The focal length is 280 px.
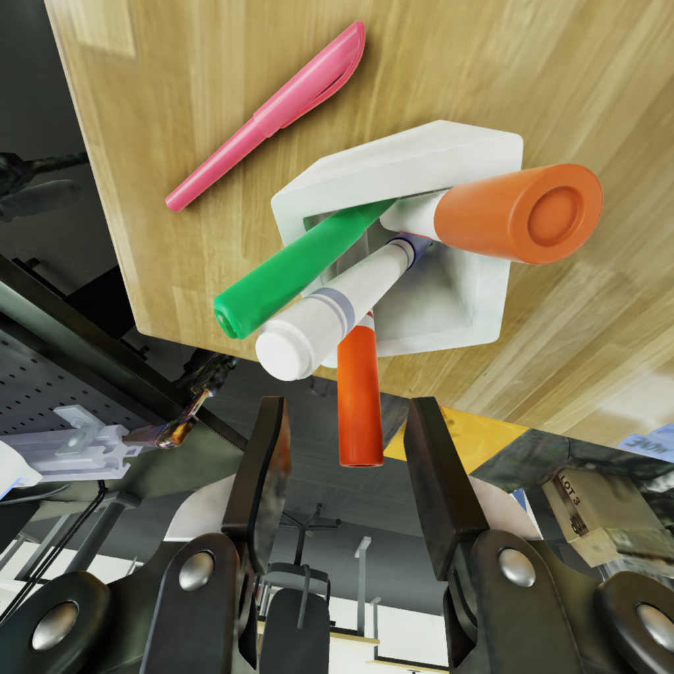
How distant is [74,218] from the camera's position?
3.242 feet

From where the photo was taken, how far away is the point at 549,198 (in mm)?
43

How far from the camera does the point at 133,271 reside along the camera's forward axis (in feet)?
0.702

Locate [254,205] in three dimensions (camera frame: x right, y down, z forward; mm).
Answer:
(-52, -83, 175)

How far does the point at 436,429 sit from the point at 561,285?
0.591 ft

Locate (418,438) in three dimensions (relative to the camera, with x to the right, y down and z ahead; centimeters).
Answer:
(2.3, 2.9, 8.0)

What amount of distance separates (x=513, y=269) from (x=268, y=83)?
0.583 feet

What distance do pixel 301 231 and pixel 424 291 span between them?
70mm

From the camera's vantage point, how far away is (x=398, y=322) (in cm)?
11.8

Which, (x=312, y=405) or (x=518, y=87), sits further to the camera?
(x=312, y=405)

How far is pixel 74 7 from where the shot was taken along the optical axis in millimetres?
128

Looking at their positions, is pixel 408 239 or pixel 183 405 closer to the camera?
pixel 408 239

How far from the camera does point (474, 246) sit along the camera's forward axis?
0.186 feet

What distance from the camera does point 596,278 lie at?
0.598 feet

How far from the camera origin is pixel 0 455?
0.277m

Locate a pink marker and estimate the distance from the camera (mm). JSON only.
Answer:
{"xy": [240, 141], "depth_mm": 145}

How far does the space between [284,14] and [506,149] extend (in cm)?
12.9

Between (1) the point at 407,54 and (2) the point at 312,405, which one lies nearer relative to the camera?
(1) the point at 407,54
